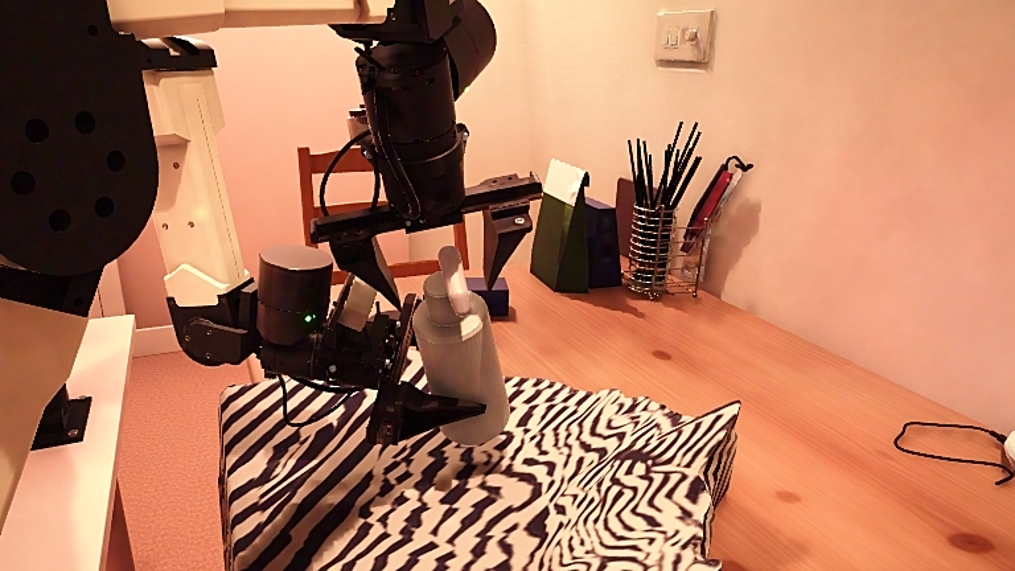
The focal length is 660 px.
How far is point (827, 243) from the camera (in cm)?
94.5
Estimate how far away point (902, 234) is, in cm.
84.4
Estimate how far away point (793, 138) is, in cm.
97.7
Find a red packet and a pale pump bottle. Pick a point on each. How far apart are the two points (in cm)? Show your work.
Red packet: pixel (699, 228), depth ≈ 110.4 cm
Pale pump bottle: pixel (473, 368), depth ≈ 55.9 cm
Offset across the image ≈ 38.7 cm
Depth offset = 110.4 − 55.9 = 54.5 cm
Total distance = √(offset across the image² + depth offset²) = √(38.7² + 54.5²) = 66.8 cm
